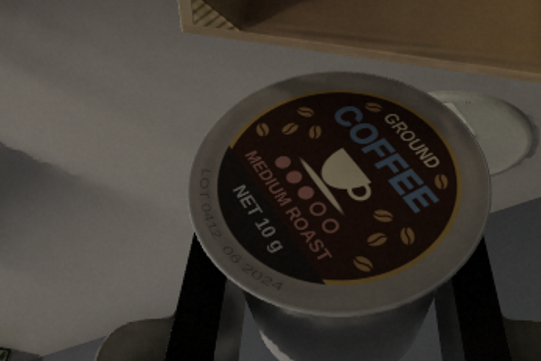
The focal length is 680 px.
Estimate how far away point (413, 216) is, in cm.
10.9
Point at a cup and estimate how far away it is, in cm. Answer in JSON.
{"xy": [336, 269], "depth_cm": 10.2}
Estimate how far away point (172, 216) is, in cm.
46.5
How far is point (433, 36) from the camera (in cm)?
20.9
